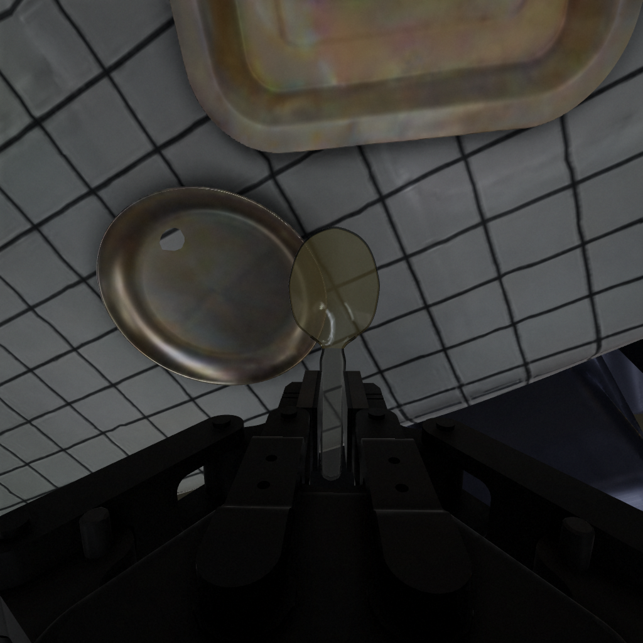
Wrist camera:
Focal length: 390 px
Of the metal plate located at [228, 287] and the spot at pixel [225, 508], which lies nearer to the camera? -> spot at pixel [225, 508]
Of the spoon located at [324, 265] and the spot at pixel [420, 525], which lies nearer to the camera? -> spot at pixel [420, 525]
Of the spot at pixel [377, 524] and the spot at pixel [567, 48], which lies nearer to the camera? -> spot at pixel [377, 524]
